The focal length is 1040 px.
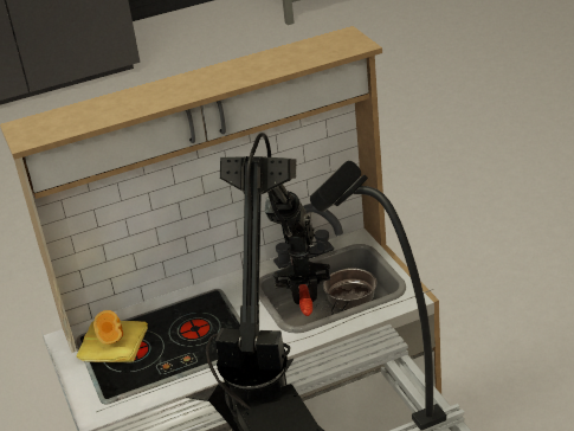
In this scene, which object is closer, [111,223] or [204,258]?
[111,223]

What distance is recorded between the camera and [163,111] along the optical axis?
1613mm

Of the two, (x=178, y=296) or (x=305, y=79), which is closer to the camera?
(x=305, y=79)

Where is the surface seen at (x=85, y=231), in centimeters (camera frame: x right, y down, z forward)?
(-34.6, 2.7, 178.3)

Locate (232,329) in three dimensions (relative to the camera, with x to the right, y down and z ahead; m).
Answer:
(-0.079, 0.165, 1.503)

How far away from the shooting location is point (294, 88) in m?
1.73

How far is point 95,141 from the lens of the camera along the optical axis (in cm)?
163.2

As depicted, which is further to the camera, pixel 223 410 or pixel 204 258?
pixel 204 258

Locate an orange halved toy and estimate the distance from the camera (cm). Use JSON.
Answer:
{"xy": [105, 333], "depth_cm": 178.5}

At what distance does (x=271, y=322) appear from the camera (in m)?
1.82

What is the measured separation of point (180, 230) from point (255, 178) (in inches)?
16.64

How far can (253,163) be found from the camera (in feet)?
4.82

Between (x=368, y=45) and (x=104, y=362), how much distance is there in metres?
0.70

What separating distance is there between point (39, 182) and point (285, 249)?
1.648 ft

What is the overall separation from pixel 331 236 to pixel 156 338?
409 mm

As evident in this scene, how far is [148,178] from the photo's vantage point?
1781 millimetres

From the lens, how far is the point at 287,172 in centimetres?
148.0

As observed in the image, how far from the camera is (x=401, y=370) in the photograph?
1.66m
